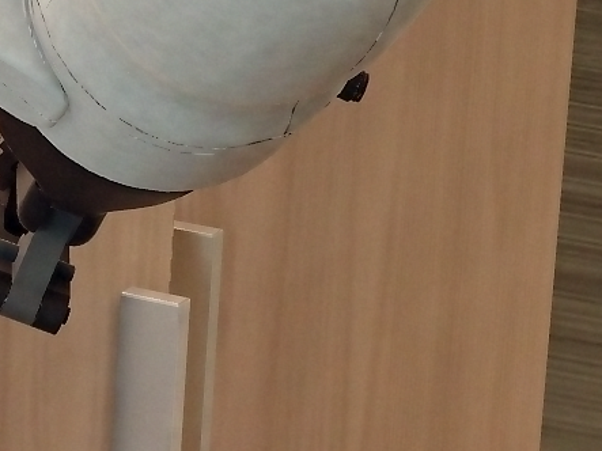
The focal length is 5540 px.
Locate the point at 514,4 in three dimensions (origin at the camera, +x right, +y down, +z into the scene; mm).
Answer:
(81, -83, 2093)

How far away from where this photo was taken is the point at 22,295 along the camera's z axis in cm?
149.0

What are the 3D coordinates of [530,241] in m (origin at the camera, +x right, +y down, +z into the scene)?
(0.090, 0.006, 2.163)

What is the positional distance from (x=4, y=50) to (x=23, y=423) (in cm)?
31.1

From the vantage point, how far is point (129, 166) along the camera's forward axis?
4.599 feet

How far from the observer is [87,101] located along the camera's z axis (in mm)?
1377

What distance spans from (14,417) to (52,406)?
1.02 inches

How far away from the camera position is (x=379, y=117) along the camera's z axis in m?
1.973

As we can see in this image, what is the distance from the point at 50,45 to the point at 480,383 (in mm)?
778

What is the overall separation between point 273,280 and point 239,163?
1.635 feet

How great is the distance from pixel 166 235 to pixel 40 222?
0.892ft

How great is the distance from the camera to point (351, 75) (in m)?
1.337

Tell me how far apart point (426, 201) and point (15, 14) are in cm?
66.4

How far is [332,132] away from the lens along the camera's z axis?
1930 mm

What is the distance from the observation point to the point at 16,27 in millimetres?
1384

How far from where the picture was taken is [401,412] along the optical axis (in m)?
2.052

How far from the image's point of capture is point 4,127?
4.771 feet

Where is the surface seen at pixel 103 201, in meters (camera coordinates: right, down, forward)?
(-0.052, -0.006, 1.458)
